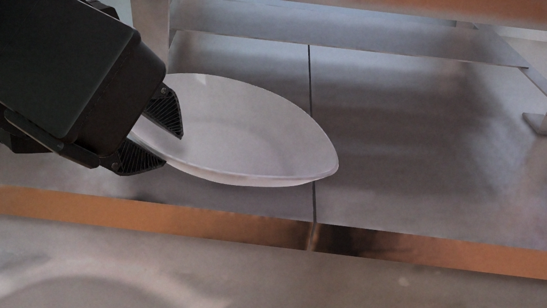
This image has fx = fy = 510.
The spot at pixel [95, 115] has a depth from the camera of 16.2 centimetres.
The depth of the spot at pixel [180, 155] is 42.2 centimetres.
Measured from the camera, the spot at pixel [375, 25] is 65.2 centimetres away.
